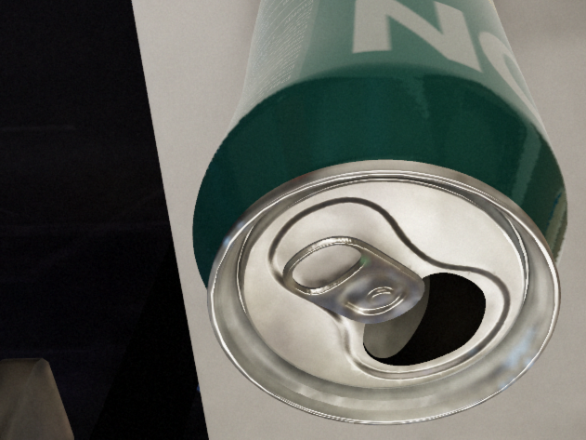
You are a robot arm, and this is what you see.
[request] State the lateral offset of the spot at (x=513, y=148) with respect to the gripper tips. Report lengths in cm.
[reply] right by 2.2
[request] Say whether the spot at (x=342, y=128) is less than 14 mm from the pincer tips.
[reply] No
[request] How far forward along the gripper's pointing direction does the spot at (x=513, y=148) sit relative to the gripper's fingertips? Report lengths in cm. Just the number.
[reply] 1.1
